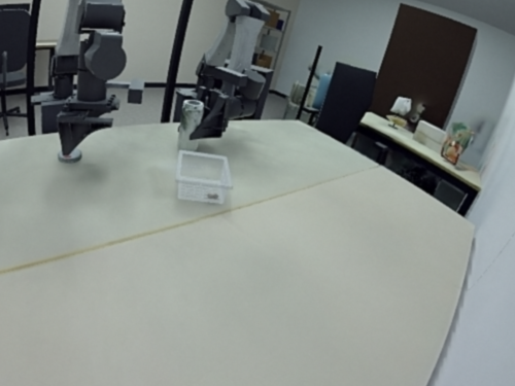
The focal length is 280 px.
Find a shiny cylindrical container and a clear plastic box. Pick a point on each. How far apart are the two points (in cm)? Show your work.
Shiny cylindrical container: pixel (187, 120), depth ≈ 60.0 cm
Clear plastic box: pixel (212, 178), depth ≈ 55.4 cm
Difference in the image plane ≈ 14.4 cm
Depth difference = 60.0 - 55.4 = 4.6 cm
Distance = sqrt(difference in the image plane^2 + depth difference^2) = sqrt(14.4^2 + 4.6^2) = 15.1 cm
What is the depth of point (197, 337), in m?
0.263
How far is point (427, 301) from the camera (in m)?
0.386
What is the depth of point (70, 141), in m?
0.422
